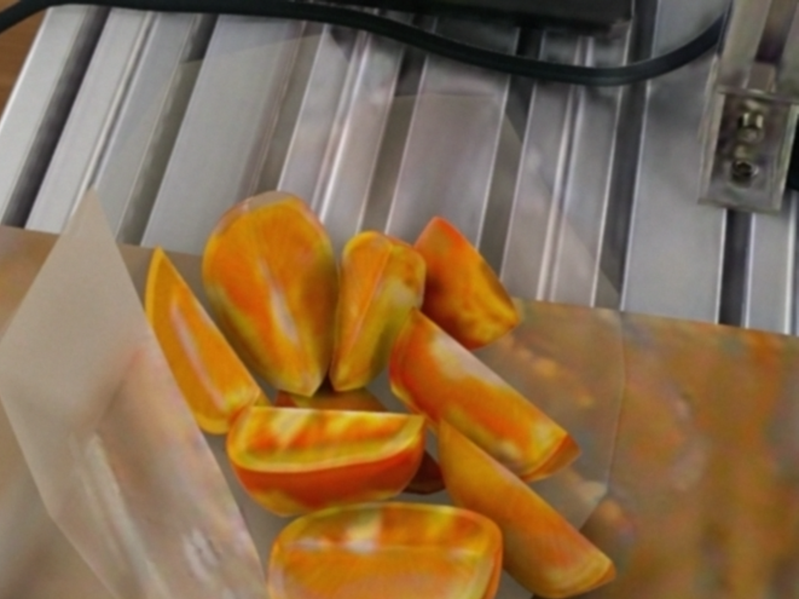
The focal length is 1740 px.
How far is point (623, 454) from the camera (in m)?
0.539
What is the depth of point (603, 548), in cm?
51.9
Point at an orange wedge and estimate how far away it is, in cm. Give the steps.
Location: (261, 277)
Opposite edges: (245, 199), (310, 395)
Span in the image = √((310 − 245)² + (395 − 199)²) = 206 px
True span ≈ 6.6 cm
Distance from the camera = focal length × true span / span in the image = 1740 × 6.6 / 206 = 55.7 cm
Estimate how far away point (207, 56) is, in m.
0.639
